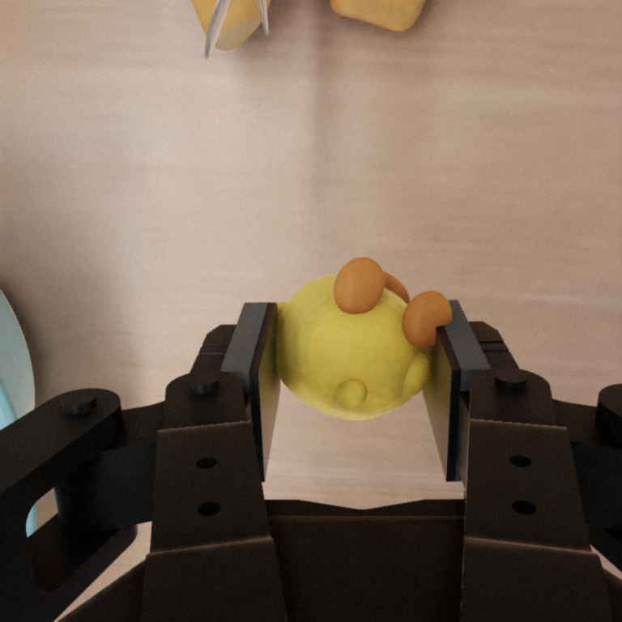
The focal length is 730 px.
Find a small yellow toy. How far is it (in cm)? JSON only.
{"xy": [367, 354], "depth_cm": 13.7}
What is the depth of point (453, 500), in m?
0.090
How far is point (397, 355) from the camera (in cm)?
13.9
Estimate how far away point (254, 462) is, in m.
0.086
